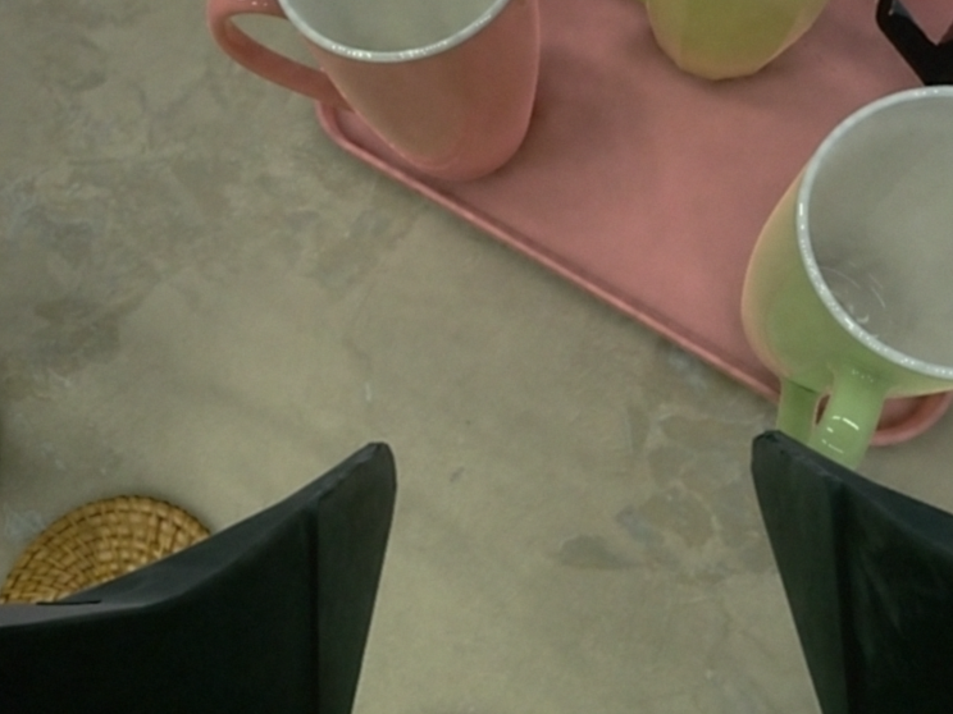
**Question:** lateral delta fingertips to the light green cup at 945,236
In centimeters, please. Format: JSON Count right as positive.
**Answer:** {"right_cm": 13.6}

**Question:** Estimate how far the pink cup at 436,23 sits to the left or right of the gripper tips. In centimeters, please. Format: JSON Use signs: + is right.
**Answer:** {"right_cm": -5.3}

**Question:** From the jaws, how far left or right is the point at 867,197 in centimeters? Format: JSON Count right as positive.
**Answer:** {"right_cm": 11.2}

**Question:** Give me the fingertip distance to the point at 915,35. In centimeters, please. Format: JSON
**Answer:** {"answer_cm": 20.7}

